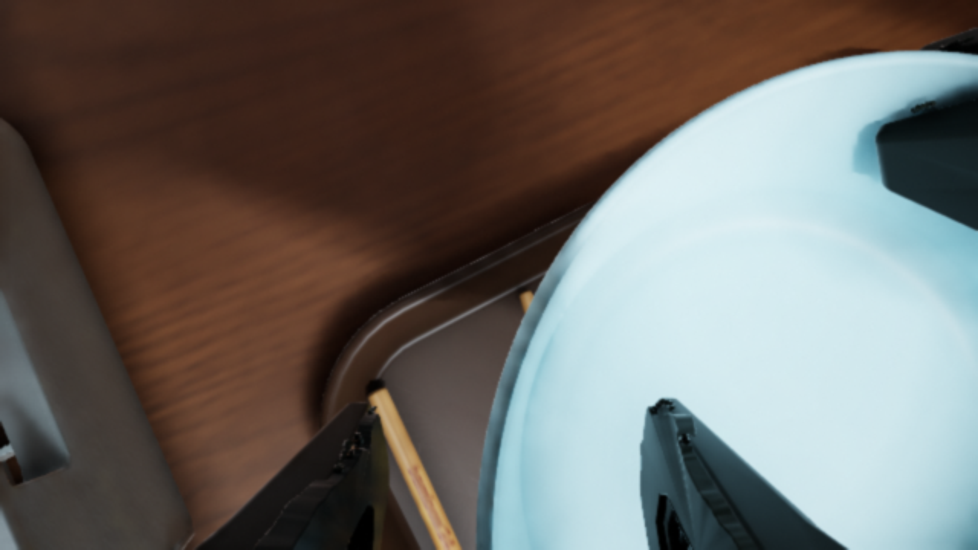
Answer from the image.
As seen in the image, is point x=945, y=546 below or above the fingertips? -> below
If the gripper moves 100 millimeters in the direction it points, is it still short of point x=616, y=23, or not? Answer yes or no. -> yes
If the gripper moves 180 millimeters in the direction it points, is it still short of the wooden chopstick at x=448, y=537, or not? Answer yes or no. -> no
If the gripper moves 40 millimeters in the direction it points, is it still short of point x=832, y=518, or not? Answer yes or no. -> no
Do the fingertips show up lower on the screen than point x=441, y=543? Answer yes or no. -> no
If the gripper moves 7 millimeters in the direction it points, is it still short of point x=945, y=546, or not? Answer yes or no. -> yes
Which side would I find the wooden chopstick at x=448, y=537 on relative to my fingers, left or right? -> left
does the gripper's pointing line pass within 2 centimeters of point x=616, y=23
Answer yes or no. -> no
